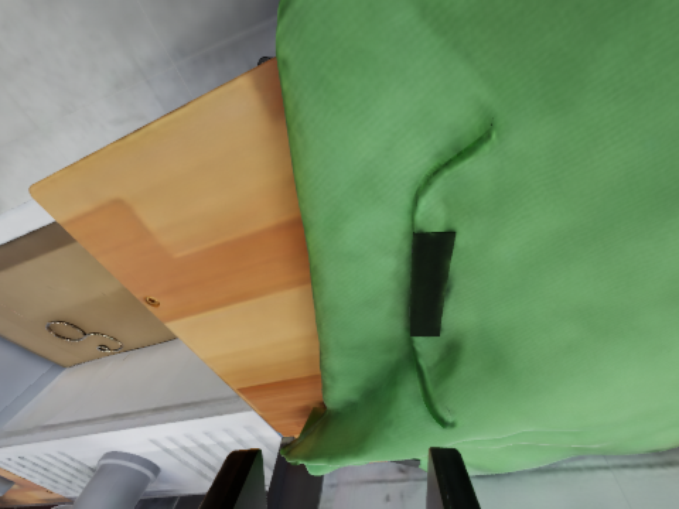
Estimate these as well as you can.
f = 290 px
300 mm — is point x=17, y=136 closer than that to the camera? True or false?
false
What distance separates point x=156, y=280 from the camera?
approx. 142 mm
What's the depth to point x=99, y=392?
approx. 311 mm
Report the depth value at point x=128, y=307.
approx. 304 mm
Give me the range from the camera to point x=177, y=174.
approx. 110 mm
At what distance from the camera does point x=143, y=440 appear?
approx. 248 mm
